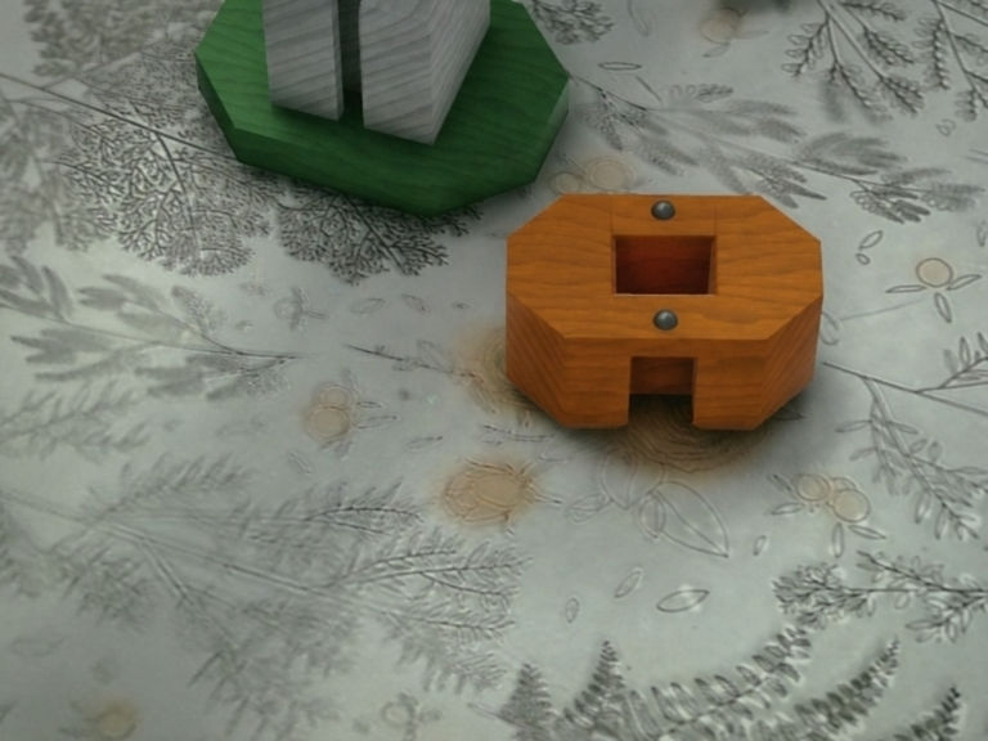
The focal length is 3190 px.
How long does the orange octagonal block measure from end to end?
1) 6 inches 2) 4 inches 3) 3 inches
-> 3)
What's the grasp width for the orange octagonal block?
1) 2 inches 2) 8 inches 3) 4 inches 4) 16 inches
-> 1)
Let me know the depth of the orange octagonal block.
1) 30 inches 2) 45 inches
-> 1)
